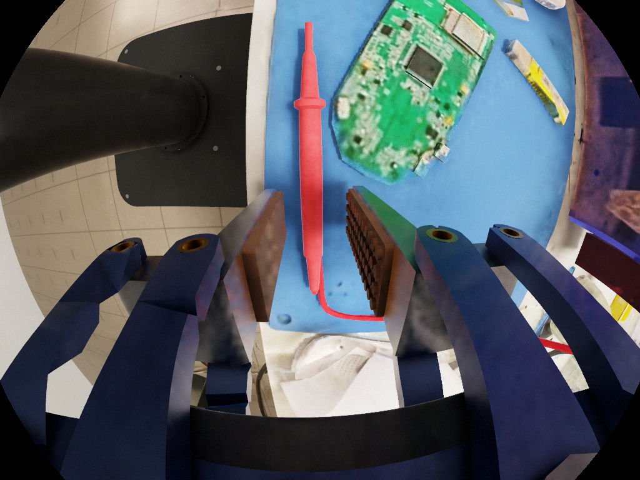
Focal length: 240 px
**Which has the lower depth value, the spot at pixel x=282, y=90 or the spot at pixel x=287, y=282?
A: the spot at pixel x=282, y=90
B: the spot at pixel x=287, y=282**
A: the spot at pixel x=282, y=90

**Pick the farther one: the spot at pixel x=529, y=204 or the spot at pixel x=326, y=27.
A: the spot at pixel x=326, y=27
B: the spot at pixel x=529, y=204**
B: the spot at pixel x=529, y=204

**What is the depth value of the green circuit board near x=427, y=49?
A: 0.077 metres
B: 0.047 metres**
A: 0.077 metres

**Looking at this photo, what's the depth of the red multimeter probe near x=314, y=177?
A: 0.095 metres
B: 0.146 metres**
A: 0.095 metres

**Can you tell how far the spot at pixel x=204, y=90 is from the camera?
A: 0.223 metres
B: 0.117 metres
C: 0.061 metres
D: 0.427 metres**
D: 0.427 metres

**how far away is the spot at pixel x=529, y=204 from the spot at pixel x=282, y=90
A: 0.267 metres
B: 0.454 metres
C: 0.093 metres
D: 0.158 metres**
D: 0.158 metres

